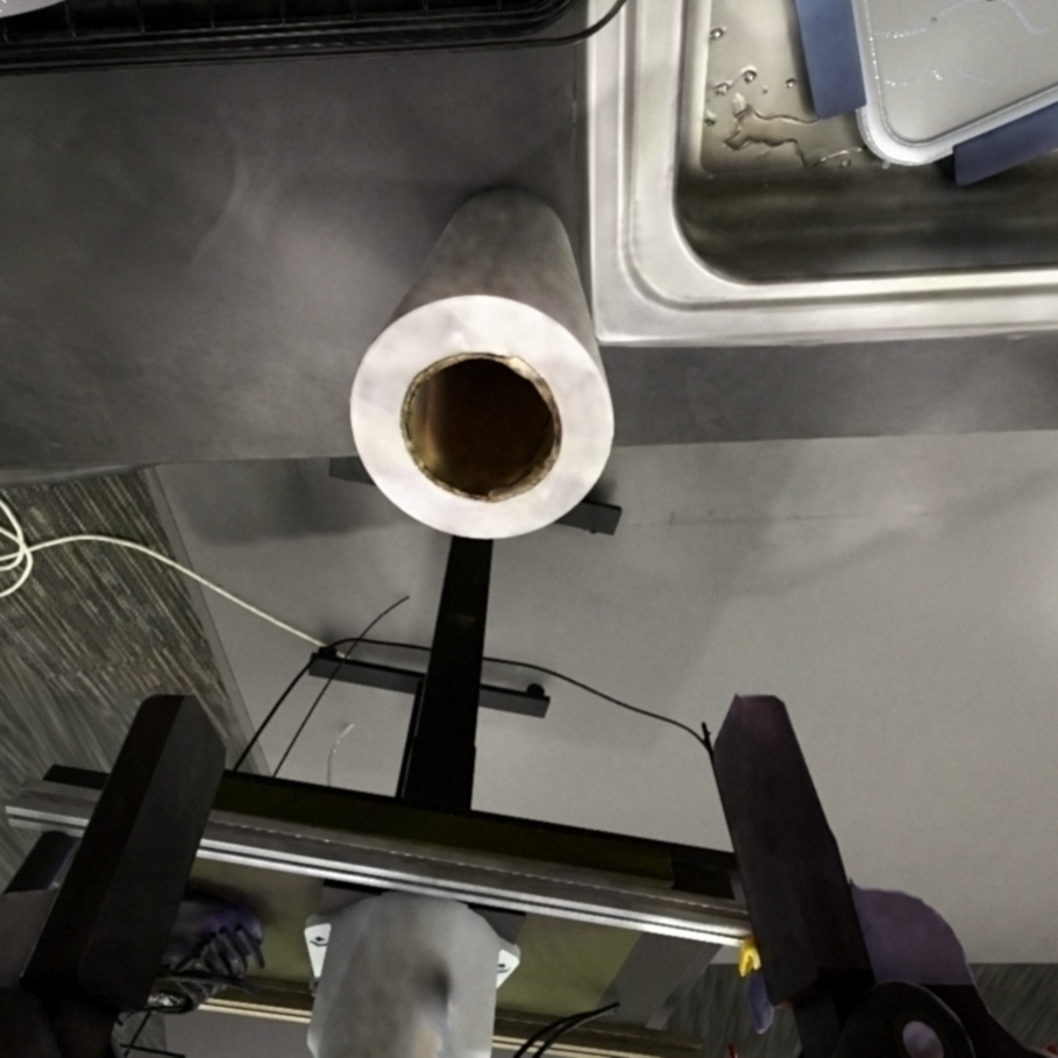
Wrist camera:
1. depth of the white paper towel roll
About 196 mm.
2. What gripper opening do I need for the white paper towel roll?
About 62 mm.
